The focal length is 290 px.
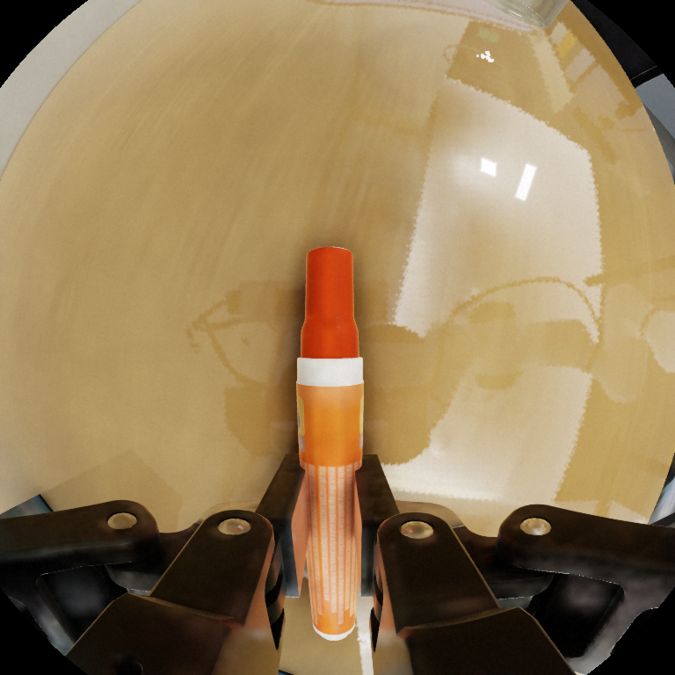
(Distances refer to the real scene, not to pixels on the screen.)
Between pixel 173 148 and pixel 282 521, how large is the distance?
0.423 ft

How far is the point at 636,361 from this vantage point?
8.9 cm

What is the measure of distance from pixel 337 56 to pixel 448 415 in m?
0.159

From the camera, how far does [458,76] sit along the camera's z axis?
90 mm

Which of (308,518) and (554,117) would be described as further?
(554,117)

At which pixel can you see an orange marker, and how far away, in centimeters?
[337,593], 6.3 centimeters

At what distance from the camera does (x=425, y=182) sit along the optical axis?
3.45 inches

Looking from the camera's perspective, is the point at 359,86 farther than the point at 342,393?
Yes

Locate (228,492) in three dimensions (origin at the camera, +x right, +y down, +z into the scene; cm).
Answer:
(-3.6, 5.2, 8.3)

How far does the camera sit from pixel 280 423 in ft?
0.276

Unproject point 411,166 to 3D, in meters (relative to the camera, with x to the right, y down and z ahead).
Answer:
(0.026, -0.060, 0.088)

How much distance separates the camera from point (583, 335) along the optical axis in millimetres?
88

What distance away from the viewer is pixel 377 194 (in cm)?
8.7

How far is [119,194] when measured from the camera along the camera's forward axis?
85 millimetres

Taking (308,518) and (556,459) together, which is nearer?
(308,518)

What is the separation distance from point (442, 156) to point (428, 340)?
6.9cm

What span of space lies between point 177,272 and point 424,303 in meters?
0.081

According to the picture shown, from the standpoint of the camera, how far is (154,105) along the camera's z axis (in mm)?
86
